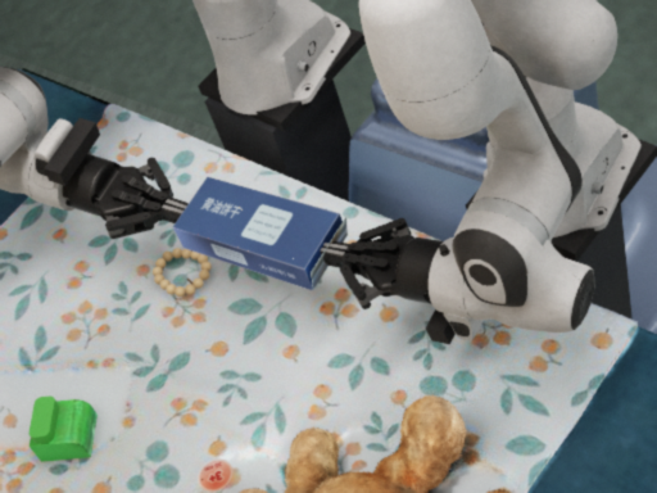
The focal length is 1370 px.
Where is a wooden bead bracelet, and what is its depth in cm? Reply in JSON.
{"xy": [187, 290], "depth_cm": 185.7}
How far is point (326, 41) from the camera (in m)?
2.071
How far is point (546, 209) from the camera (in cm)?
145.9
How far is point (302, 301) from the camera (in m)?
1.817
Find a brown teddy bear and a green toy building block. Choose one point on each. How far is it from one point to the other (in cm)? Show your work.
Brown teddy bear: at (440, 443), depth: about 155.3 cm
Green toy building block: at (60, 424), depth: about 173.3 cm
Offset across the image: about 46.5 cm
Depth offset = 173.3 - 155.3 = 18.0 cm
Straight-line distance = sqrt(offset across the image^2 + depth offset^2) = sqrt(46.5^2 + 18.0^2) = 49.9 cm
